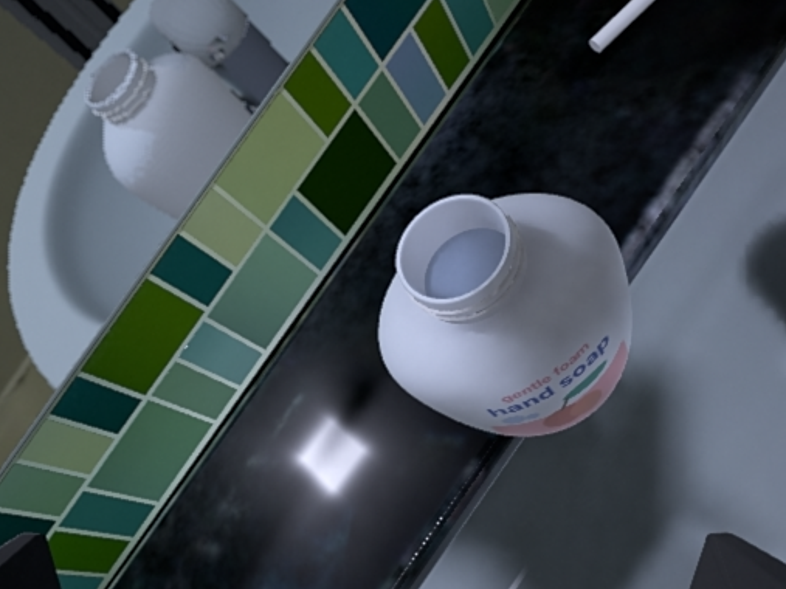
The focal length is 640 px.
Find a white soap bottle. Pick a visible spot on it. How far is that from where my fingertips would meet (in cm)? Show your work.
Where the fingertips would meet: pixel (375, 563), depth ≈ 9.1 cm
White soap bottle: pixel (530, 295), depth ≈ 18.4 cm
Ahead = object depth - fingertip depth = 18.4 - 9.1 = 9.3 cm
Right of the fingertips ≈ 4.7 cm
Down from the fingertips ≈ -4.1 cm
Total distance = √(ahead² + right² + down²) = √(9.3² + 4.7² + (-4.1)²) = 11.2 cm
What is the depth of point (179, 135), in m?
0.238
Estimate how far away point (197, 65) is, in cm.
23.1
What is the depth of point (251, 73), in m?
0.247
